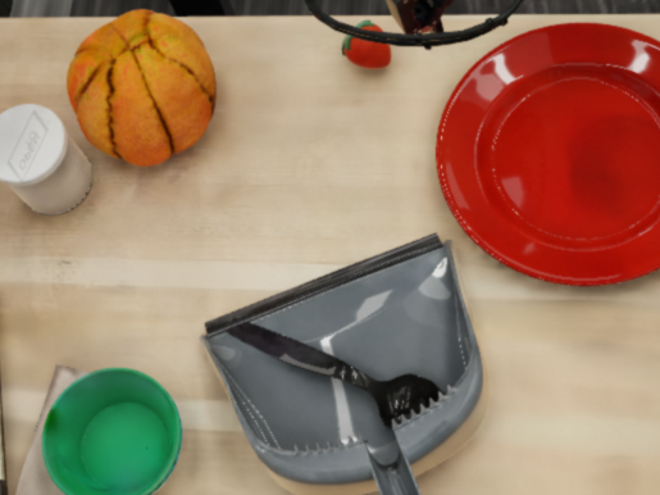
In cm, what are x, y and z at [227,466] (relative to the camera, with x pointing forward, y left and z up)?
(102.8, 8.9, -19.0)

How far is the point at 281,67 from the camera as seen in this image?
115.9cm

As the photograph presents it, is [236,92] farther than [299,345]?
Yes

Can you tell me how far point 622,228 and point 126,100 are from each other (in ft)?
1.495

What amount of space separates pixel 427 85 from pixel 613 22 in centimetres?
18.5

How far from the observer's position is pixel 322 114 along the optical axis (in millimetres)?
1135

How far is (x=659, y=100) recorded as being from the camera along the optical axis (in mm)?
1078

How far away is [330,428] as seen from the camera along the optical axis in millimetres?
1022

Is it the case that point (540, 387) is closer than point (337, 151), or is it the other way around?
point (540, 387)

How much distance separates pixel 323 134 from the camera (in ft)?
3.698

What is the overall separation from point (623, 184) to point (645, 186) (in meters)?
0.019

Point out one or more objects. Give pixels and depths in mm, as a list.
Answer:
- green bowl [85,446]: 1037 mm
- red plate [533,116]: 1099 mm
- orange pumpkin [167,86]: 1059 mm
- black utensil [404,399]: 1021 mm
- dark gray dustpan [313,412]: 1028 mm

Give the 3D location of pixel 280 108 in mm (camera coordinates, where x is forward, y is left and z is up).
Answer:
(1143, 48, 135)

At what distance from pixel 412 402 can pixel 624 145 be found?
11.97 inches

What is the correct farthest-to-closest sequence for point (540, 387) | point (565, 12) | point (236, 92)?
point (565, 12), point (236, 92), point (540, 387)

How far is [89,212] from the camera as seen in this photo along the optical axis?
44.61 inches

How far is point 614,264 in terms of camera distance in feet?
3.343

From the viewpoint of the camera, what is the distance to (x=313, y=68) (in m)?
1.154
